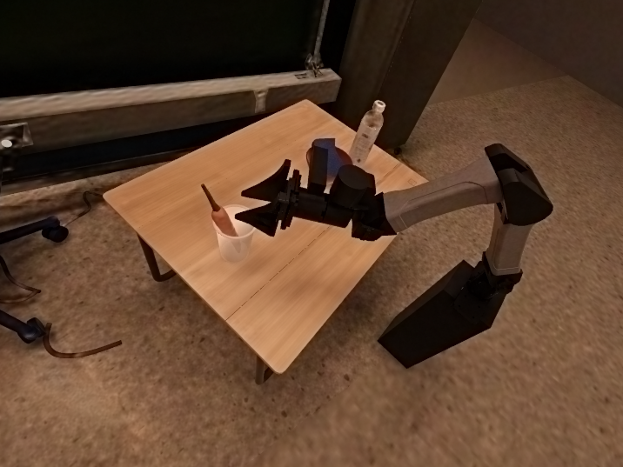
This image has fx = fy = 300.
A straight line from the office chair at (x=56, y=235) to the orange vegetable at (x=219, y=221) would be 0.849 m long.
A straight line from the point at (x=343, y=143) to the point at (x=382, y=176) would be 0.188 m long.
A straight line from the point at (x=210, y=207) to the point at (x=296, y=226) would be 0.227 m long.
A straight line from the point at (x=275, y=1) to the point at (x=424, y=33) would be 0.617 m long.
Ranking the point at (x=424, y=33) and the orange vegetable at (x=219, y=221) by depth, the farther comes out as the point at (x=424, y=33).
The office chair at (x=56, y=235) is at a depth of 1.060 m.
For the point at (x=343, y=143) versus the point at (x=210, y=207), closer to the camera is the point at (x=210, y=207).
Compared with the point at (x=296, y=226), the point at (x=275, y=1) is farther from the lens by 0.364 m.
